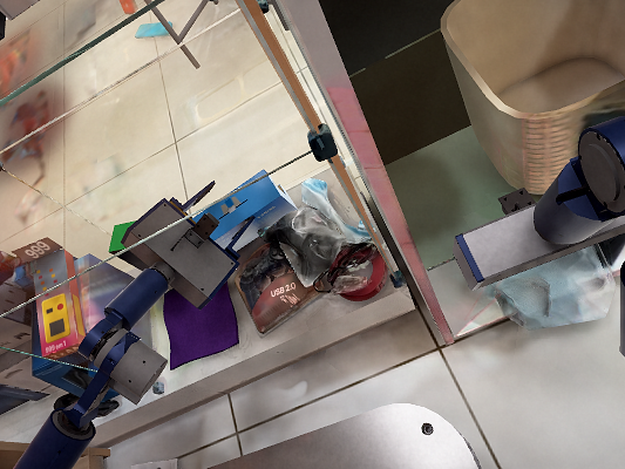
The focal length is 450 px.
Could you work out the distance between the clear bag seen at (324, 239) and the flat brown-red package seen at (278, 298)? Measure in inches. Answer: 5.3in
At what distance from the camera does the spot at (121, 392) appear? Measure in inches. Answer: 21.4in
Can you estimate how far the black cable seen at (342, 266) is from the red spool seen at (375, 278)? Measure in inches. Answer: 2.4in
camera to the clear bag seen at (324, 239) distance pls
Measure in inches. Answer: 32.5in
